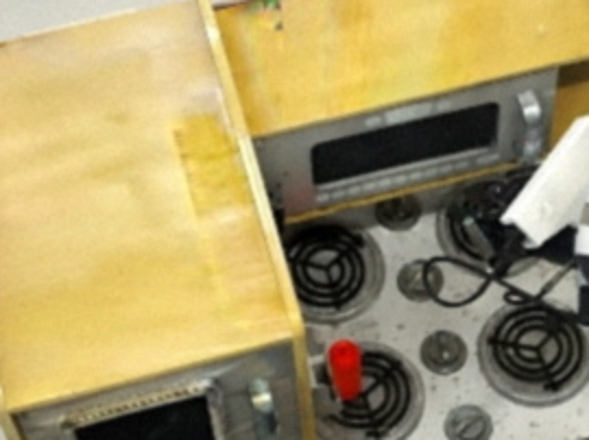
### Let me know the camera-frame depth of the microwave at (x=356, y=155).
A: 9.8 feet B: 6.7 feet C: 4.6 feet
B

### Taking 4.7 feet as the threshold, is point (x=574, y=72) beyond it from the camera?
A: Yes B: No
A

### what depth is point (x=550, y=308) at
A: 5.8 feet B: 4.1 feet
A

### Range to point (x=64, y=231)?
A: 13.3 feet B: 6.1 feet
B

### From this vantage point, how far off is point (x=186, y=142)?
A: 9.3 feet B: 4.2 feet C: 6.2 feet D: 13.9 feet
C

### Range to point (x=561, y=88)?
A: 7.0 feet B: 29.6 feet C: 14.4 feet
A

